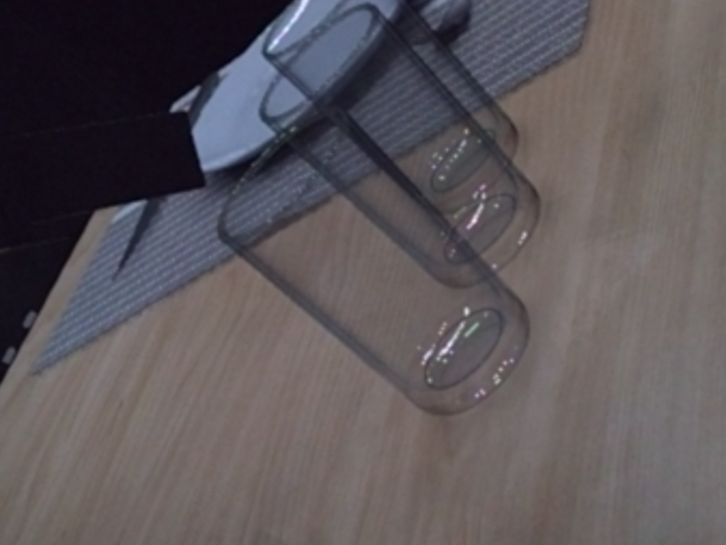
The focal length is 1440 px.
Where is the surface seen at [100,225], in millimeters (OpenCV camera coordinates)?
(-196, -35, 1089)

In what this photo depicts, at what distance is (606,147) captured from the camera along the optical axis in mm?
601

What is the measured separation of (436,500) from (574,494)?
6.9 centimetres

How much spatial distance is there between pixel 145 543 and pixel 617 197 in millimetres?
268

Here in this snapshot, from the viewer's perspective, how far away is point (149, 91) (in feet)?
7.01

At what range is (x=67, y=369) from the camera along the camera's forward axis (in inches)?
35.89

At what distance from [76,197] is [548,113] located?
30.9cm

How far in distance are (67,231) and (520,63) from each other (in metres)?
0.30

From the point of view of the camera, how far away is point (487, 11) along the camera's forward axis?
0.80 metres

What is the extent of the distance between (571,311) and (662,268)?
0.04 m

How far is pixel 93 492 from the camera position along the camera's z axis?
0.74 m

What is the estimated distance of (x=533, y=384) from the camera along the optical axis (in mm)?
518

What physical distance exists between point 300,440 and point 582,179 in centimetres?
16.3

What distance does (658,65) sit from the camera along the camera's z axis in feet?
2.03

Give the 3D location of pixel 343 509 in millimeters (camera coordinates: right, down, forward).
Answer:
(-7, 91, 554)

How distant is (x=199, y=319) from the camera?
80.5cm

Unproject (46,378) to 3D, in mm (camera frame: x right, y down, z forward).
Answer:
(-203, 68, 931)

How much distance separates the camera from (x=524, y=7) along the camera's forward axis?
768 mm
